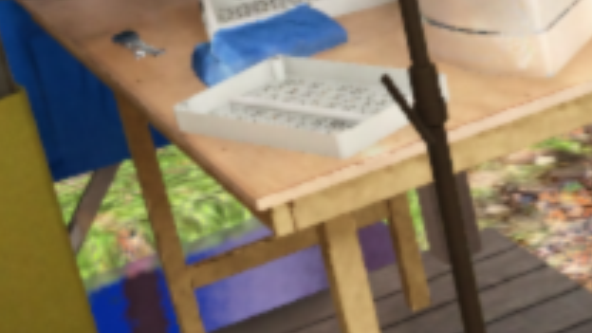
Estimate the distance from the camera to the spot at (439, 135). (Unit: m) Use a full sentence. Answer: The spot at (439, 135) appears at a camera distance of 1.48 m.
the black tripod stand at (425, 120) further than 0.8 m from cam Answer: yes
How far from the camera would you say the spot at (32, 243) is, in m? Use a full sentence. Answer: The depth of the spot at (32, 243) is 2.12 m.
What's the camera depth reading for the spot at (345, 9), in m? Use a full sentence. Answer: The spot at (345, 9) appears at a camera distance of 2.25 m.
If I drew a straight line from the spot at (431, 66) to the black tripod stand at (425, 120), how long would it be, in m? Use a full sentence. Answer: In the real scene, the spot at (431, 66) and the black tripod stand at (425, 120) are separated by 0.05 m, point to point.
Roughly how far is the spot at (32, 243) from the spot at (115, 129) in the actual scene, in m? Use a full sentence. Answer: Going straight from the spot at (32, 243) to the spot at (115, 129) covers 0.87 m.
